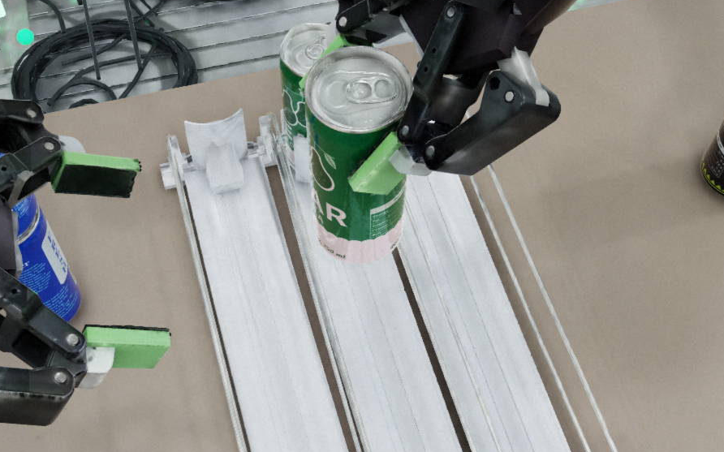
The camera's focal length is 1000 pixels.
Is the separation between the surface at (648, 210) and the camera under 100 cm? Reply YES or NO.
YES.

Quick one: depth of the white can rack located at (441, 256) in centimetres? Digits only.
78.1

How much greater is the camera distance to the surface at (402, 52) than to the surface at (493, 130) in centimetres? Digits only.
48.5

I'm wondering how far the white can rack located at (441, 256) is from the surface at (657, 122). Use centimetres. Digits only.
23.6

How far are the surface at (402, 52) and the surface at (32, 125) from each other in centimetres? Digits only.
49.7

